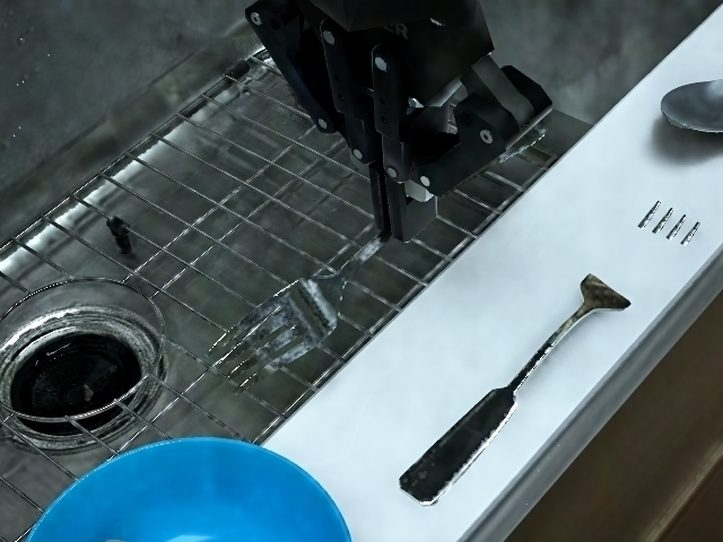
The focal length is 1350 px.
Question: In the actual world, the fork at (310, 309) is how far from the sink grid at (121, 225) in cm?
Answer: 44.3 cm

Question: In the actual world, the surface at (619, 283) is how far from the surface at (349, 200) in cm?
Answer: 41.1 cm

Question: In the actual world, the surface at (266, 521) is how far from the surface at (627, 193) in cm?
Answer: 23.4 cm

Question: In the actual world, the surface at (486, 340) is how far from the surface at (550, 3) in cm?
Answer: 39.9 cm

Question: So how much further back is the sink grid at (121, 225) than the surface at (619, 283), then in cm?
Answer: 35.0 cm

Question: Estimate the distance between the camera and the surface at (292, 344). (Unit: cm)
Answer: 88.3 cm

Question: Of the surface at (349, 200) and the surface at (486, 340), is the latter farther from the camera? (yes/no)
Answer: no

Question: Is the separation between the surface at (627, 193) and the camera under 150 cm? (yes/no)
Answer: yes

